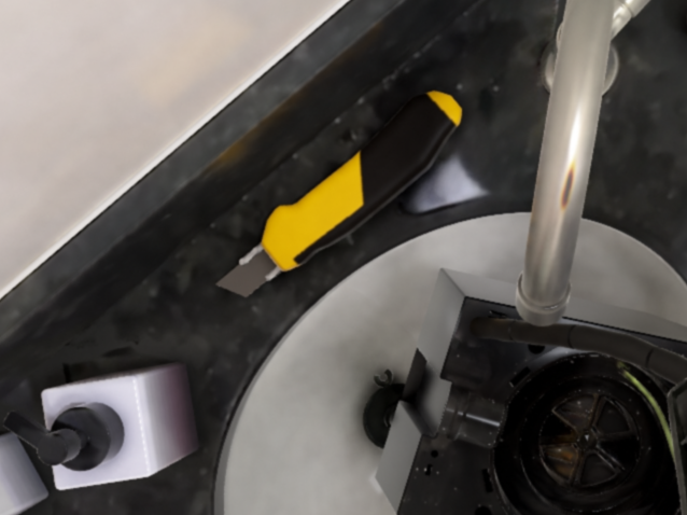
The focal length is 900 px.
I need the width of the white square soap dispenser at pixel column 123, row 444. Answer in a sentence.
The real width of the white square soap dispenser at pixel column 123, row 444 is roughly 0.058 m.

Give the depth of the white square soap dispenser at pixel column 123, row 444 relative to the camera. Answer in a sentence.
The depth at the white square soap dispenser at pixel column 123, row 444 is 0.479 m.

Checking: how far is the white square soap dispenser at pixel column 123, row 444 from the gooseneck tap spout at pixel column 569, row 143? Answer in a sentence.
The real-world distance between the white square soap dispenser at pixel column 123, row 444 and the gooseneck tap spout at pixel column 569, row 143 is approximately 0.314 m.

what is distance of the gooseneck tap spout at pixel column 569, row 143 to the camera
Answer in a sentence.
The camera sees the gooseneck tap spout at pixel column 569, row 143 at a depth of 0.296 m.

